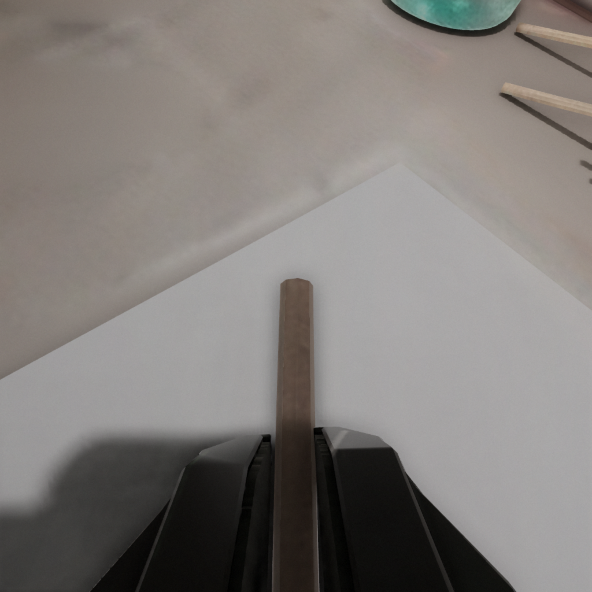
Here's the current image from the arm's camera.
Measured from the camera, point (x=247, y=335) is 9.9 cm away.
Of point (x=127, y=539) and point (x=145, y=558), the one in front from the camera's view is point (x=145, y=558).
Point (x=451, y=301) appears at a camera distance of 11.0 cm.
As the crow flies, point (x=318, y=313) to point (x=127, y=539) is 5.8 cm.
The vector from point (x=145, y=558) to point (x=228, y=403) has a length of 4.6 cm.
